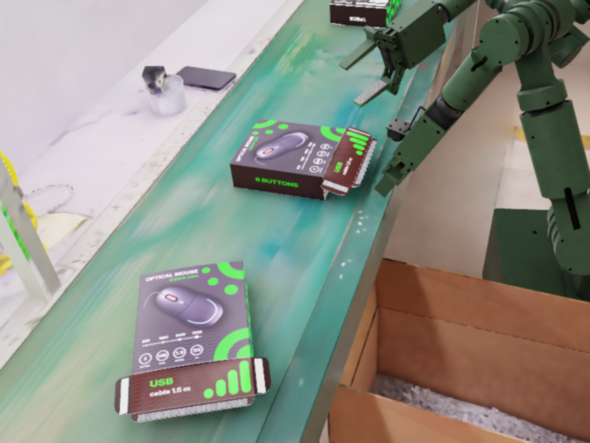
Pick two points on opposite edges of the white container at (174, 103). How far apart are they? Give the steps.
True size ≈ 7.9 cm
Opposite edges: (150, 100), (184, 89)
Size in pixels = √((184 - 150)² + (100 - 89)²) = 36 px
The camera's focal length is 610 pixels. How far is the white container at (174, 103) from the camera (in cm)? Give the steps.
Depth = focal length × true size / size in pixels = 610 × 7.9 / 36 = 133.9 cm
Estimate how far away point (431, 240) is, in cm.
212.5
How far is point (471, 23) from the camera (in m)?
2.44
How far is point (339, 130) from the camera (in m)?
1.20
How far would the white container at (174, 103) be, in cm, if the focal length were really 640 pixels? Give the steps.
Depth = focal length × true size / size in pixels = 640 × 7.9 / 36 = 140.4 cm
